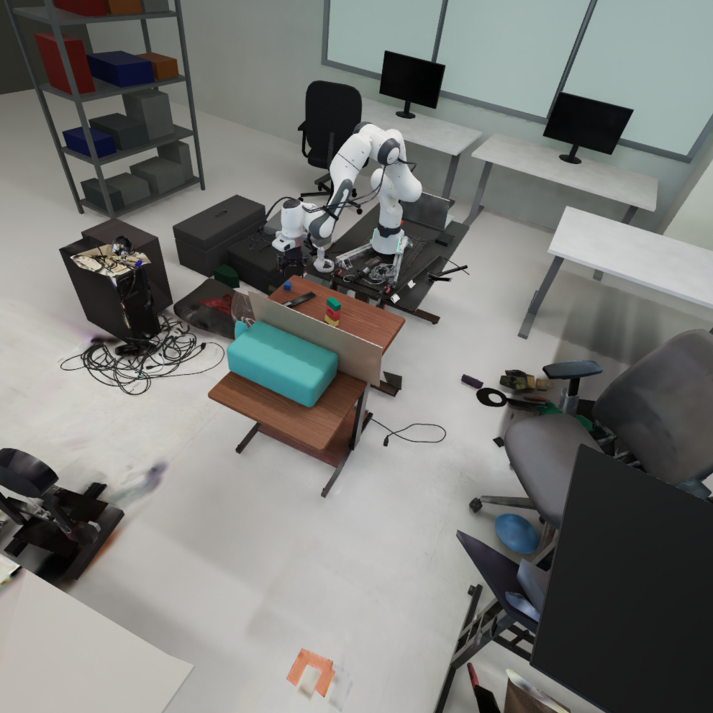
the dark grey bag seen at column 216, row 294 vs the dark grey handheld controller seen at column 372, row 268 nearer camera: The dark grey handheld controller.
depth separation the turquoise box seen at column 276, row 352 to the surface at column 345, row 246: 0.65 meters.
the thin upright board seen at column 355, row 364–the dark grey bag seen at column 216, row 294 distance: 1.51 meters.
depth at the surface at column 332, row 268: 2.20 meters.
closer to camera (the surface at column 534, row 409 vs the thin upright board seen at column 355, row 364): The thin upright board seen at column 355, row 364.
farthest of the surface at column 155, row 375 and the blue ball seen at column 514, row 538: The surface at column 155, row 375.
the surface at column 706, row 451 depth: 1.51 meters.
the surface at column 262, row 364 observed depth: 1.70 meters.
